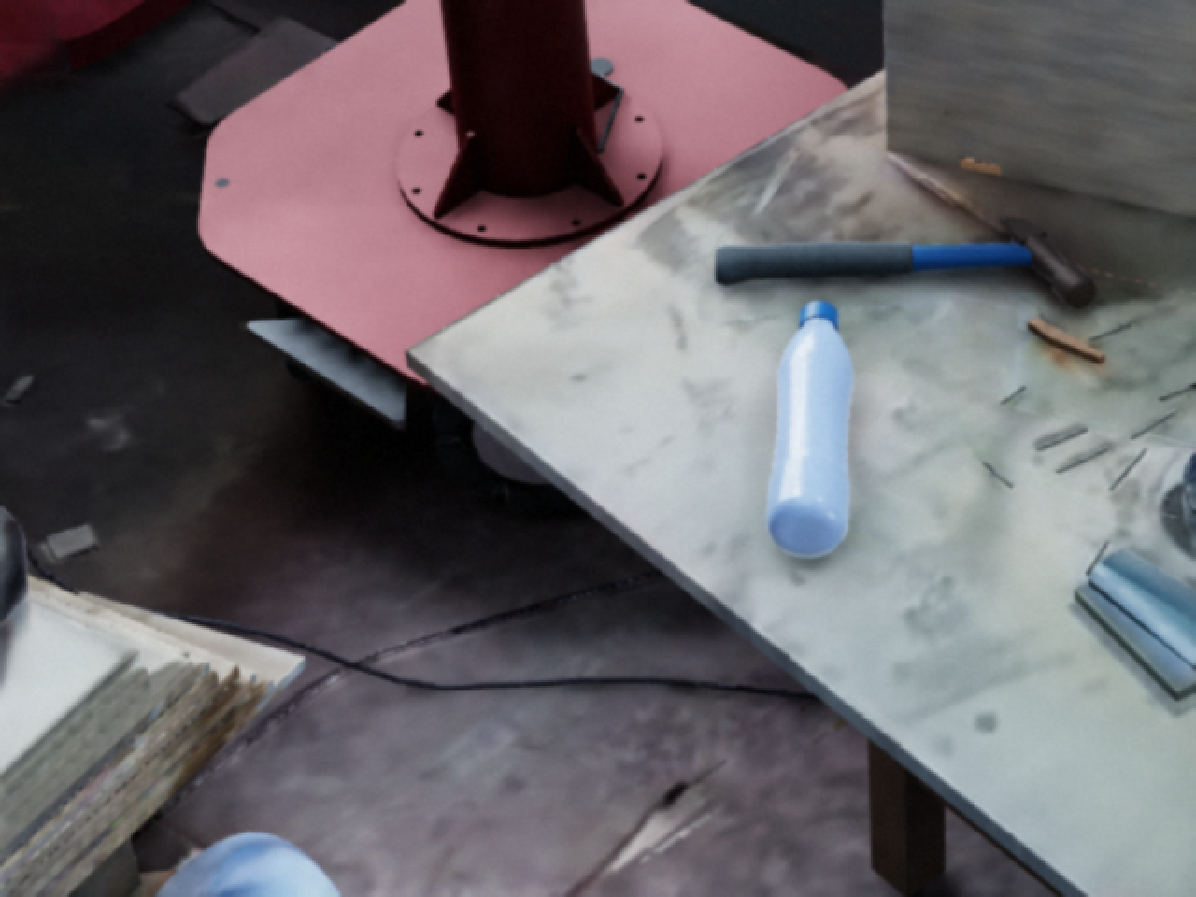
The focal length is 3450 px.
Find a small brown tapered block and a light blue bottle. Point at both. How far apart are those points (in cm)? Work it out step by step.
Small brown tapered block: pixel (1060, 341), depth ≈ 257.7 cm
Light blue bottle: pixel (810, 531), depth ≈ 241.6 cm
Offset in the image plane ≈ 24.1 cm
Depth offset = 257.7 − 241.6 = 16.1 cm
Distance = √(offset in the image plane² + depth offset²) = √(24.1² + 16.1²) = 29.0 cm
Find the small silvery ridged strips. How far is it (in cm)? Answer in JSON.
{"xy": [1150, 621], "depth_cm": 235.5}
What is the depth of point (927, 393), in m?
2.558
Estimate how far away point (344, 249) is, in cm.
316.9
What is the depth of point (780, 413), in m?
2.493
